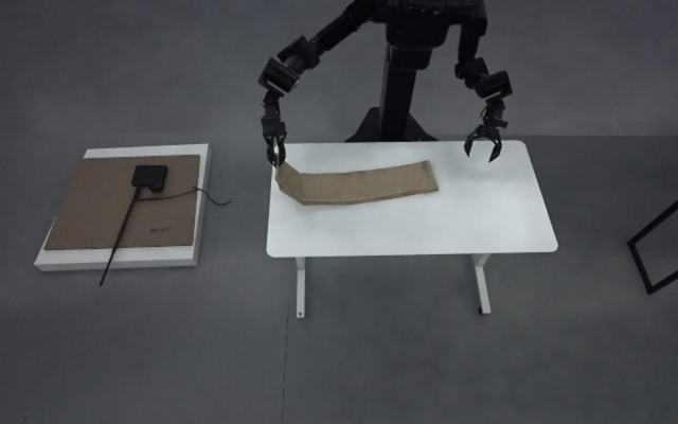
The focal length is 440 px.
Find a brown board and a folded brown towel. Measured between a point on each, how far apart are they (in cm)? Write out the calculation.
Brown board: at (84, 200), depth ≈ 270.7 cm
Folded brown towel: at (286, 177), depth ≈ 179.7 cm
Offset in the image plane ≈ 135.5 cm
Depth offset = 270.7 − 179.7 = 91.0 cm
Straight-line distance = √(offset in the image plane² + depth offset²) = √(135.5² + 91.0²) = 163.2 cm
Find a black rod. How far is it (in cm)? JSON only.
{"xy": [159, 176], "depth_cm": 274.9}
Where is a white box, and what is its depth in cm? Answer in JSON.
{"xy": [129, 257], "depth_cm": 252.1}
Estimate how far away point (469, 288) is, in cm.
254.6
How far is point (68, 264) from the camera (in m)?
2.509
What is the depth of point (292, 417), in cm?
217.7
